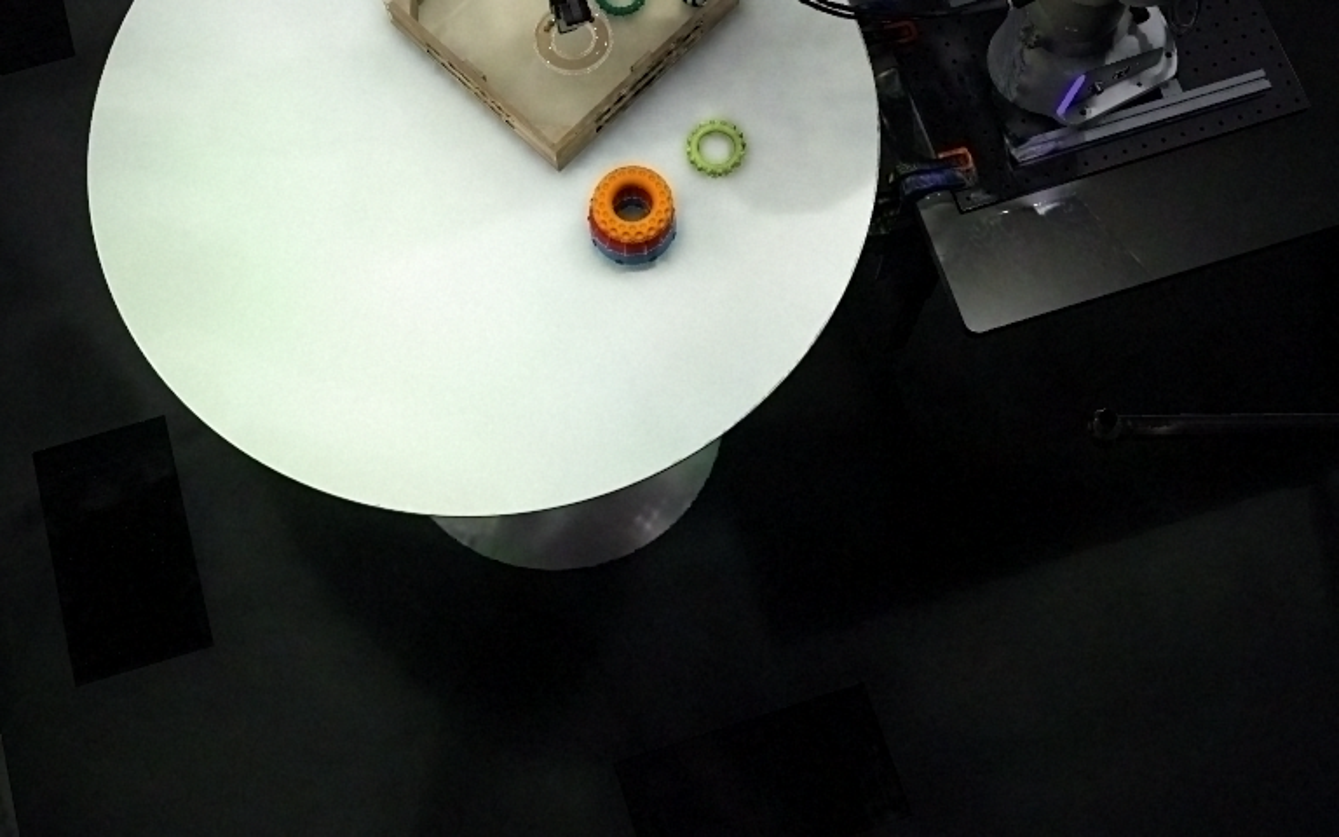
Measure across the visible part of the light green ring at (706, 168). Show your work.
Physical size ≈ 6.3 cm
Opposite edges: (689, 148), (744, 148)
Apparent size = 744 - 689 = 55 px
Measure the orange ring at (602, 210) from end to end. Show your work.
Physical size ≈ 8.8 cm
Opposite edges: (591, 204), (672, 204)
Apparent size = 672 - 591 = 81 px
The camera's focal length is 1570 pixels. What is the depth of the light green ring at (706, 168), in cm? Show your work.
Distance from the camera = focal length * physical size / apparent size = 1570 * 6.3 / 55 = 179.8 cm
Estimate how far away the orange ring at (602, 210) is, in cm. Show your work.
Distance from the camera = focal length * physical size / apparent size = 1570 * 8.8 / 81 = 170.6 cm
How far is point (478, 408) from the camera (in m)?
1.714
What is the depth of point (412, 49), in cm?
184.3
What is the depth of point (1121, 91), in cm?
187.1
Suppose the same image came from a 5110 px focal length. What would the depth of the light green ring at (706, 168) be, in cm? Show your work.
Distance from the camera = focal length * physical size / apparent size = 5110 * 6.3 / 55 = 585.3 cm
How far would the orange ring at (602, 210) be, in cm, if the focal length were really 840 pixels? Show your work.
Distance from the camera = focal length * physical size / apparent size = 840 * 8.8 / 81 = 91.3 cm
